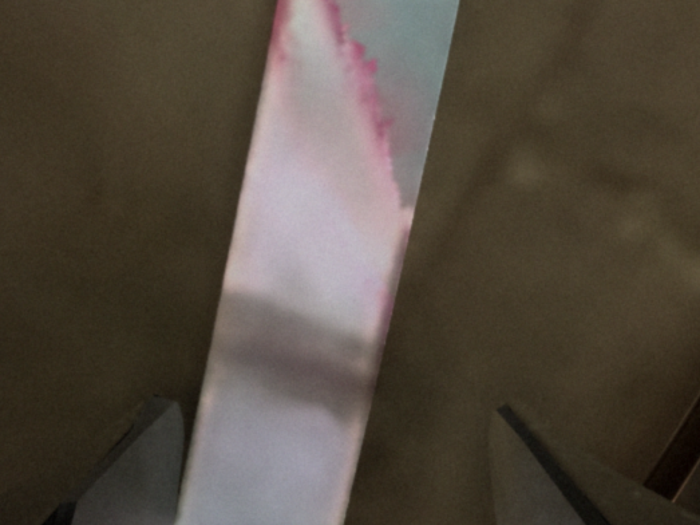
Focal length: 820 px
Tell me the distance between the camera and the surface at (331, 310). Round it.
16 cm
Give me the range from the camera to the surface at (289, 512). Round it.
16 cm
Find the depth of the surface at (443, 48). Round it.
15 cm
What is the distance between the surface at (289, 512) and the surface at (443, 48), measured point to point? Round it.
9 cm
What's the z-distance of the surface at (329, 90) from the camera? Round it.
15 cm
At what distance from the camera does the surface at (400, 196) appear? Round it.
15 cm
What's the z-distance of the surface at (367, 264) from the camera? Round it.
16 cm
